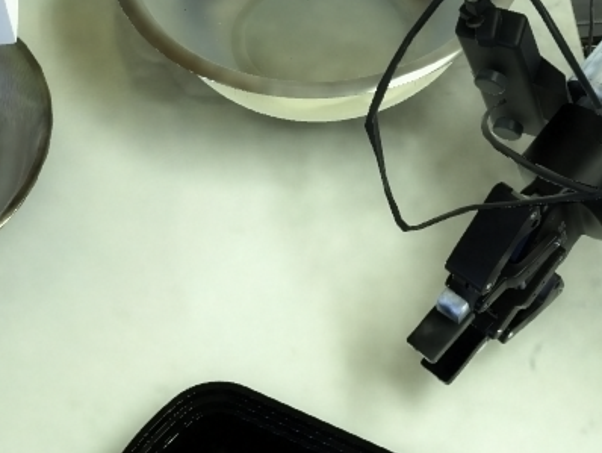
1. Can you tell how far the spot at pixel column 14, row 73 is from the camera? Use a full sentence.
Seen from the camera, the spot at pixel column 14, row 73 lies at a depth of 115.8 cm.
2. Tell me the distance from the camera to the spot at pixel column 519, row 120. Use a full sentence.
In camera coordinates, the spot at pixel column 519, row 120 has a depth of 109.3 cm.
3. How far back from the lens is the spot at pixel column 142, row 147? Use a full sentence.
From where the picture was taken, the spot at pixel column 142, row 147 is about 120.5 cm away.
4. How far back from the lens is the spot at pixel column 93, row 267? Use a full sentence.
The spot at pixel column 93, row 267 lies at roughly 114.4 cm from the camera.
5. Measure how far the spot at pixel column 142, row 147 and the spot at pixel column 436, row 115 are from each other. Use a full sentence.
The spot at pixel column 142, row 147 and the spot at pixel column 436, row 115 sit about 20.5 cm from each other.
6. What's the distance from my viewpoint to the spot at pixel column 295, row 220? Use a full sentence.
From where the picture was taken, the spot at pixel column 295, row 220 is about 116.0 cm away.
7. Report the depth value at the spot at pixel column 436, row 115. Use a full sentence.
From the lens, the spot at pixel column 436, row 115 is about 120.9 cm away.
